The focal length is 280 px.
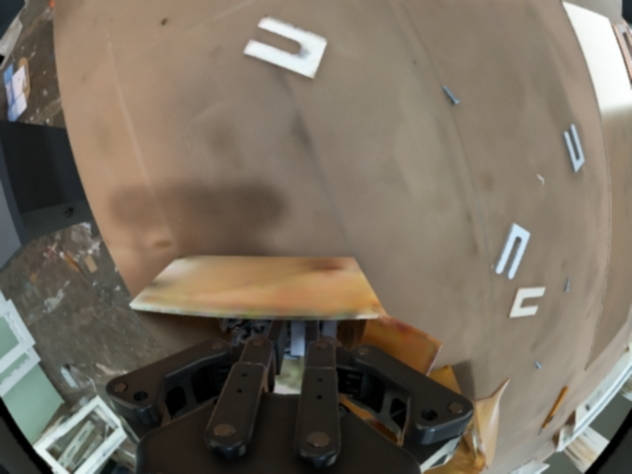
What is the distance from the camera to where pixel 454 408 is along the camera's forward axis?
0.070m

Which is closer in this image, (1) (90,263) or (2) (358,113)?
(2) (358,113)

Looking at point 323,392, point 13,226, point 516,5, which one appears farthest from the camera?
point 516,5

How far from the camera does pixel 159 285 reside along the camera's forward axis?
13.5cm

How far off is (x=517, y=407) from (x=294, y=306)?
1.462 ft

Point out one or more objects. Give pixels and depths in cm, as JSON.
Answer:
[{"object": "u-shaped packer", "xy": [515, 261], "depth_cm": 22.3}]

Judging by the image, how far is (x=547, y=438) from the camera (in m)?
0.391

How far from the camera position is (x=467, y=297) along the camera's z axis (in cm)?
22.8

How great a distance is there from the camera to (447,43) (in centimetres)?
17.4

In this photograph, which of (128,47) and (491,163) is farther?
(491,163)

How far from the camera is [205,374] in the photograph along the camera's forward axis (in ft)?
0.370

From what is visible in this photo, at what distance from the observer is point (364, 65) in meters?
0.173

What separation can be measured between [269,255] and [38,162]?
0.356 meters

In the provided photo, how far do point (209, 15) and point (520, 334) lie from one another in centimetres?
44.4

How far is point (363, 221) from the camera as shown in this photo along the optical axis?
0.199 m

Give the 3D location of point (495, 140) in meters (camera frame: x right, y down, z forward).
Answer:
(0.157, -0.084, 0.198)

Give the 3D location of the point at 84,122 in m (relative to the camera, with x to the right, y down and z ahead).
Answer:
(-0.184, -0.091, 0.152)

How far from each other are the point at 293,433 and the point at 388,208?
0.539 ft
